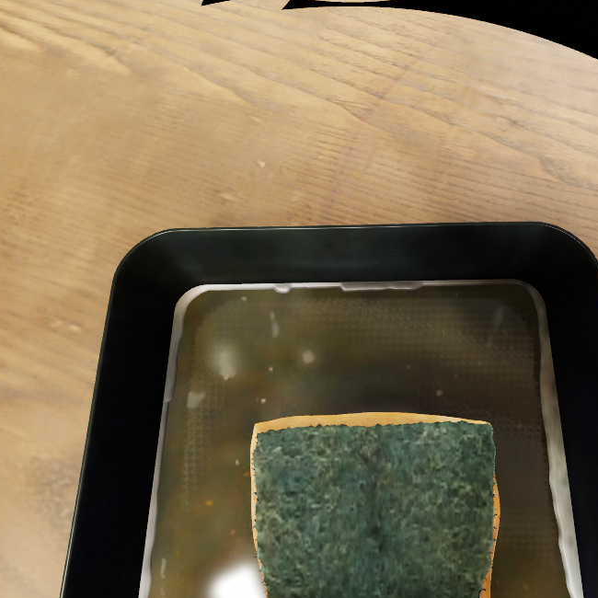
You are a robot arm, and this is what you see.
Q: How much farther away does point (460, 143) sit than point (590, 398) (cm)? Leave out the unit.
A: 8.7
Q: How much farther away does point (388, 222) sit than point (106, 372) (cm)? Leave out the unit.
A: 5.1
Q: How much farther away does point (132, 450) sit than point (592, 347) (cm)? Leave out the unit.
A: 2.9
